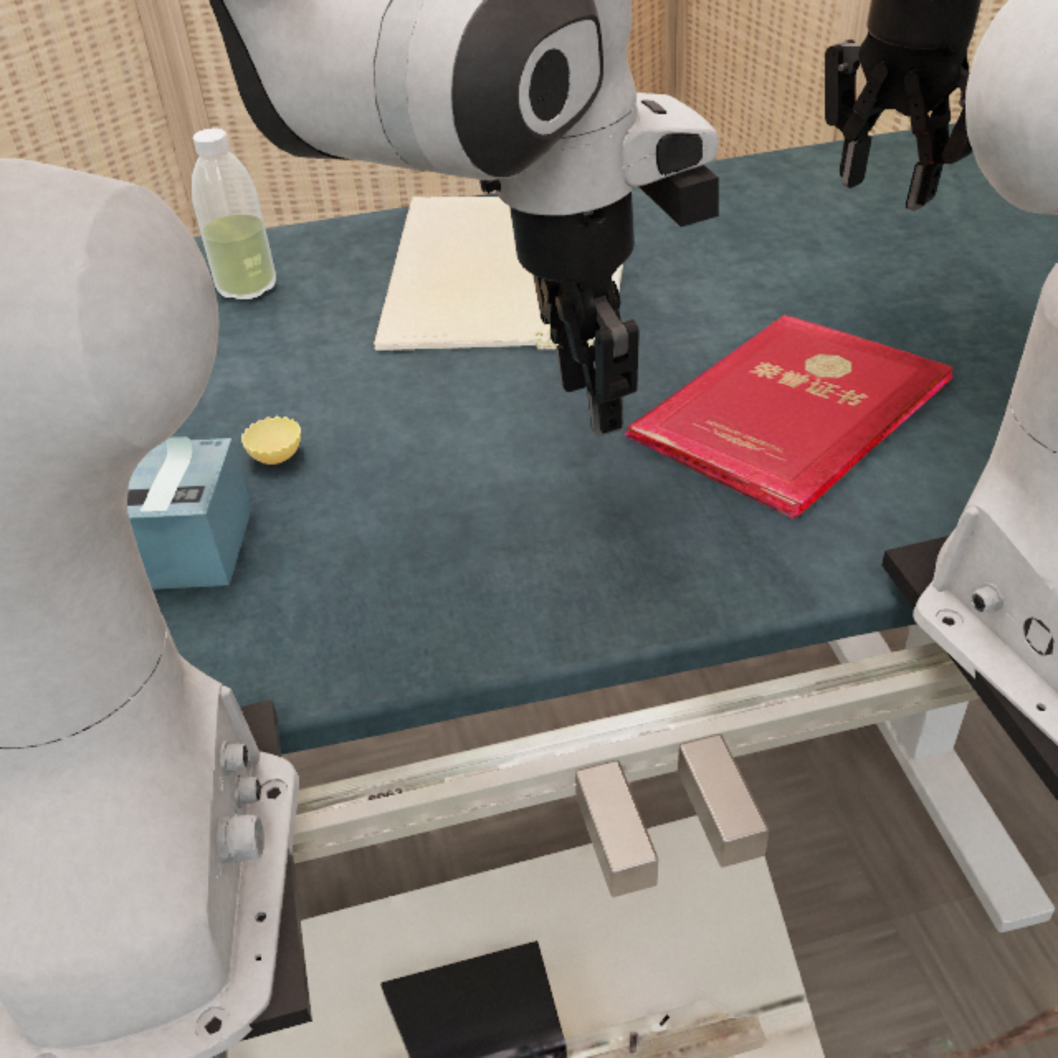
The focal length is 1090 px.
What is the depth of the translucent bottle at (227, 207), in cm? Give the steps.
True size ≈ 13.9 cm
Opposite edges: (214, 155), (250, 298)
Size in the image = √((250 - 214)² + (298 - 155)²) = 147 px
Depth = focal length × true size / size in the image = 1090 × 13.9 / 147 = 103.1 cm
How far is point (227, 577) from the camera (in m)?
0.781
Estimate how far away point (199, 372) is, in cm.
39.7
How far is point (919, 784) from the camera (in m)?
1.470
